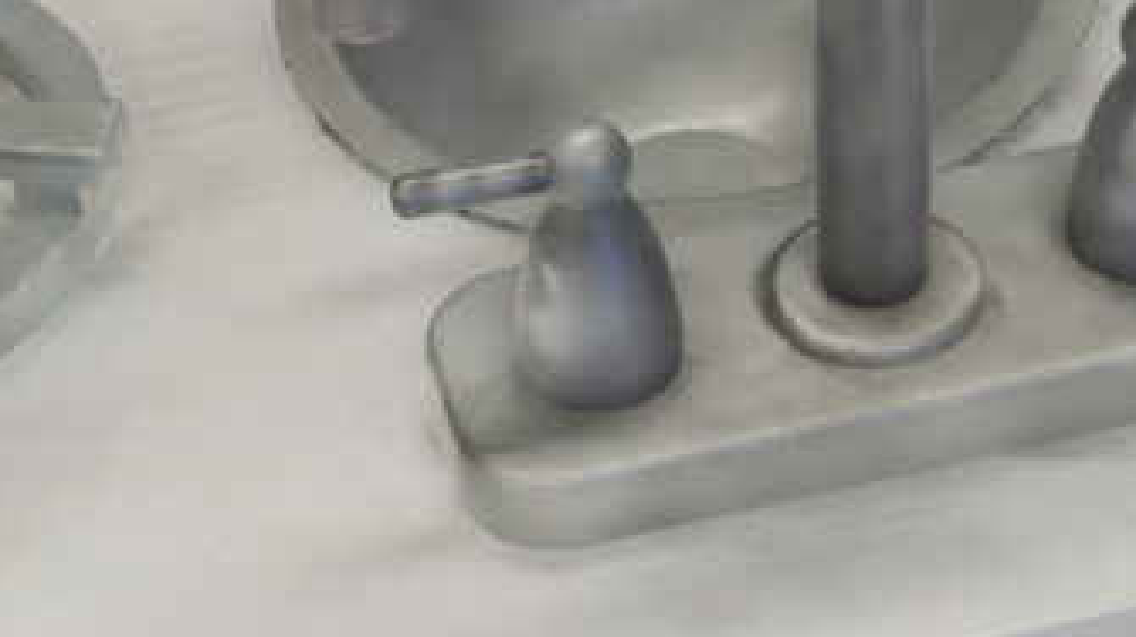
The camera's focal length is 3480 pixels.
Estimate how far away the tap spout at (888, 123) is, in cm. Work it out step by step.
Real span ≈ 1.9 cm
Endpoints: (814, 123), (932, 123)
Span in pixels = 932 - 814 = 118 px
Depth = focal length × real span / span in pixels = 3480 × 1.9 / 118 = 56.0 cm
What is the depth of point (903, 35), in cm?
56.1
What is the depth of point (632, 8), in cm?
77.3
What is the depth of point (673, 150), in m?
0.763
